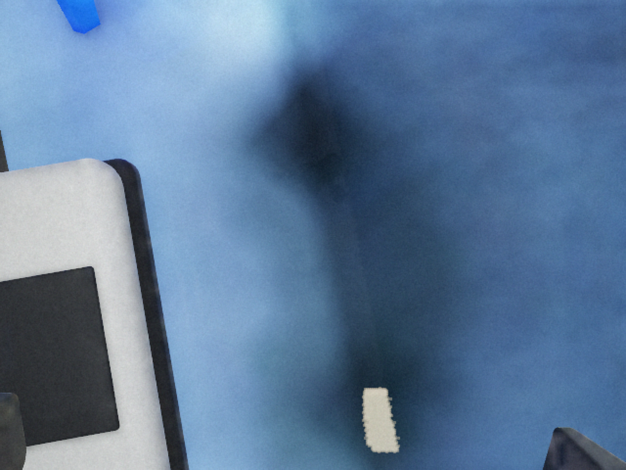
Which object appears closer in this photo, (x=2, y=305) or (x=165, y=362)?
(x=2, y=305)

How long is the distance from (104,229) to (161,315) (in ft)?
0.558

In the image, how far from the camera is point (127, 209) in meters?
0.884

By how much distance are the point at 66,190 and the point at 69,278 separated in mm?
107

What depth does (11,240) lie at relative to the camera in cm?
79.2

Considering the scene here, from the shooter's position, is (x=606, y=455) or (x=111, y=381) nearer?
(x=606, y=455)

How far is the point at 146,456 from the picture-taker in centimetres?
79.6

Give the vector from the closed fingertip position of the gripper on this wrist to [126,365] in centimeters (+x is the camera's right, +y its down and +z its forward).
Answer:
(-22.2, 12.4, 68.4)

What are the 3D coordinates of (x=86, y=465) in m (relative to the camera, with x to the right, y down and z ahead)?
(-0.272, 0.277, 0.785)

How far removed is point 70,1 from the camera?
0.909 meters

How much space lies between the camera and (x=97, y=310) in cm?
78.5

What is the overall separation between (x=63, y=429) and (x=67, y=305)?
0.484ft

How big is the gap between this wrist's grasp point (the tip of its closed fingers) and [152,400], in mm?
752

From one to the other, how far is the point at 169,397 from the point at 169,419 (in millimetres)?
29

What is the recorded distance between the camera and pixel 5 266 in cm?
79.0

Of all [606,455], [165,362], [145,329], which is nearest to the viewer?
[606,455]

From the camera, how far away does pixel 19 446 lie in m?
0.110

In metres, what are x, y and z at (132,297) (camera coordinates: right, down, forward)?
(-0.225, 0.078, 0.816)

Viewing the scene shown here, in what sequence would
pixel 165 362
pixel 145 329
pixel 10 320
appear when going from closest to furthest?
pixel 10 320
pixel 145 329
pixel 165 362

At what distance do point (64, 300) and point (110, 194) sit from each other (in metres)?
0.139

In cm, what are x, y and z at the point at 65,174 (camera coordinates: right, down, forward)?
(-30.3, -7.4, 80.0)

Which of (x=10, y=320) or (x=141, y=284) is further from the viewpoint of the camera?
(x=141, y=284)

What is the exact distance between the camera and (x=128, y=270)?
0.818m

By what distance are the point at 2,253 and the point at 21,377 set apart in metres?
0.151

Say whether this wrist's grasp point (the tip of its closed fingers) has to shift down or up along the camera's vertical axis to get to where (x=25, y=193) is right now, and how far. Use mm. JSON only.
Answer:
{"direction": "up", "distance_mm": 85}

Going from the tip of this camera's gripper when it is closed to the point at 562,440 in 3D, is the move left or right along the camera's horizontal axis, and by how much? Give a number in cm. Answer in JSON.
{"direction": "right", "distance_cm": 4.5}

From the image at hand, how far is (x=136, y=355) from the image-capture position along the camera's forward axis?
2.645ft
